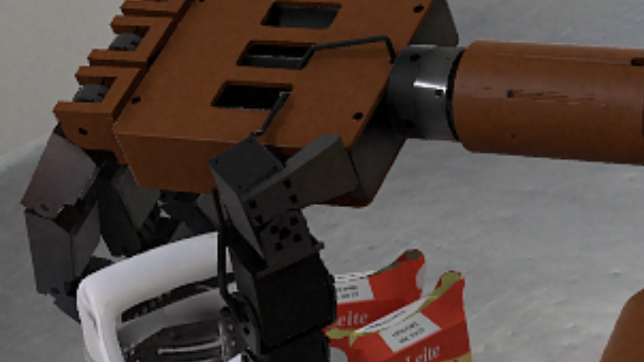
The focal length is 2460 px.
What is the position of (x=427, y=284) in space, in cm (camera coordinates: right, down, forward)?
(6.8, 6.7, 159.8)

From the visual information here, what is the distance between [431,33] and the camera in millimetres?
1126

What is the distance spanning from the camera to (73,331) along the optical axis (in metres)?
1.585

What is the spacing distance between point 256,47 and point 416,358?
217 mm

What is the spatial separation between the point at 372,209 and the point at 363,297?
0.363 meters

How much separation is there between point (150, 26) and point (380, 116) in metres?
0.138

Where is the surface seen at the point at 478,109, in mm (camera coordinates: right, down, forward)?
(68, -31, 1065)

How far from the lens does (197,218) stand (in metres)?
1.281

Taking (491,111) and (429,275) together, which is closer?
(491,111)

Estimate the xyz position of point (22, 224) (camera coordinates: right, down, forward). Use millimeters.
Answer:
(-211, 31, 1728)

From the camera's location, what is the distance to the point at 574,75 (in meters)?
1.046

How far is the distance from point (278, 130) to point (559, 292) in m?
0.524

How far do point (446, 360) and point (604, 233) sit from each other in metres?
0.357

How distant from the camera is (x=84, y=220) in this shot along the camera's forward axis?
47.68 inches

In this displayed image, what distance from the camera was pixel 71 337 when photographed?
1578 mm

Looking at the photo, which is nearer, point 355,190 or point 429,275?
point 355,190

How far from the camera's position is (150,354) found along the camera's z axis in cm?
126.8

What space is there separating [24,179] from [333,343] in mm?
572

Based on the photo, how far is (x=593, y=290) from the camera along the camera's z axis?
61.83 inches

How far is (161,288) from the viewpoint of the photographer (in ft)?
3.878
